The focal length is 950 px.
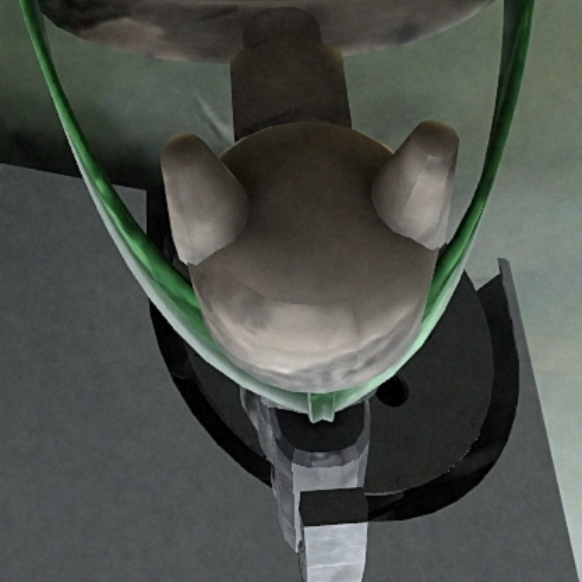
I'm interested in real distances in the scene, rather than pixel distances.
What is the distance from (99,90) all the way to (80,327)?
124mm

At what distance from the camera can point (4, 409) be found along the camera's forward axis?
368mm

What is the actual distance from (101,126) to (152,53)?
0.286m

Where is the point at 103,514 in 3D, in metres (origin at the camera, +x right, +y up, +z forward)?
(-0.072, -0.085, 0.368)

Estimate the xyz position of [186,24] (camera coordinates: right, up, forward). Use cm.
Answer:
(-2.1, 5.4, 19.2)

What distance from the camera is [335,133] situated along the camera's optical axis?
13.9 cm

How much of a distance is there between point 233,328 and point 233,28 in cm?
8.3

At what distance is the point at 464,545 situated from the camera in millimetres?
436

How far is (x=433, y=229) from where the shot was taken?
0.131 metres

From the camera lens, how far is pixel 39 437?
0.369 meters

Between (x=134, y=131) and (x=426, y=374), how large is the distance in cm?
19.2

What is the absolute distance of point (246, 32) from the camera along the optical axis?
190mm

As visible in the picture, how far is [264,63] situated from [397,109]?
1.043 feet

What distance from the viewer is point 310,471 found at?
167 mm

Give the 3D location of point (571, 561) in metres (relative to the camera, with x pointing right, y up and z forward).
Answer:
(0.134, -0.129, 0.460)

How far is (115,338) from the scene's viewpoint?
1.321 feet

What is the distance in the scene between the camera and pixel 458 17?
0.669ft

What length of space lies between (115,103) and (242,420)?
0.551ft
